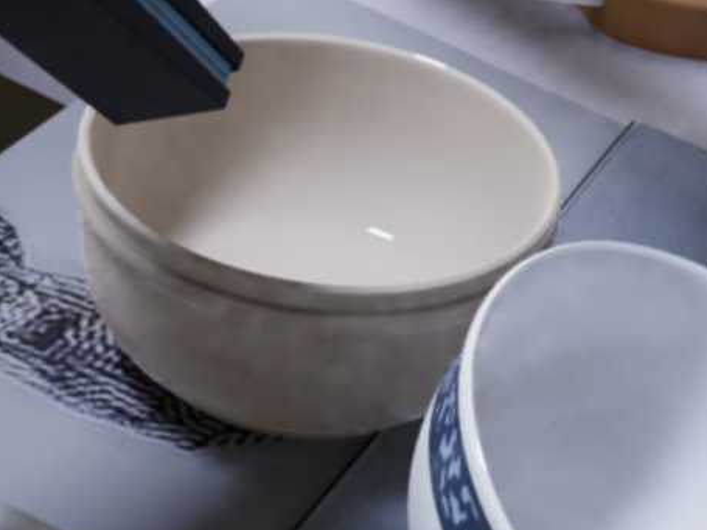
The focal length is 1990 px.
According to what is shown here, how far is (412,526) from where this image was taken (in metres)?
0.40

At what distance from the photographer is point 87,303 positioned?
1.790 ft

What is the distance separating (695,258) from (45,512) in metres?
0.22

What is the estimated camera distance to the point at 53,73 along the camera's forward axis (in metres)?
0.40

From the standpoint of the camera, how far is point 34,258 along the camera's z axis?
1.837 ft

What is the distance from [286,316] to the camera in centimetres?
46.1

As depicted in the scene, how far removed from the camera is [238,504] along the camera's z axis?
0.49m

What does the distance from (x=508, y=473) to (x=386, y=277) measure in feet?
0.41

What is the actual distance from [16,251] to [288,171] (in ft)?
0.26

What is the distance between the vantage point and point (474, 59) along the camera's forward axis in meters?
0.69

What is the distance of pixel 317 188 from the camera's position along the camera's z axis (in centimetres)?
57.4

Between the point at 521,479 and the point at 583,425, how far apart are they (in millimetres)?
21

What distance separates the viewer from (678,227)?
0.61 metres

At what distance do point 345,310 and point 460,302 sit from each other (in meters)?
0.03

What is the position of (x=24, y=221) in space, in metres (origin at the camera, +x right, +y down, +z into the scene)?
(-0.094, -0.013, 0.574)

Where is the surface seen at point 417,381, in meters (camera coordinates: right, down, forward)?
(0.015, 0.028, 0.483)

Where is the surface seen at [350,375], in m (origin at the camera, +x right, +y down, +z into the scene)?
(-0.001, 0.026, 0.474)
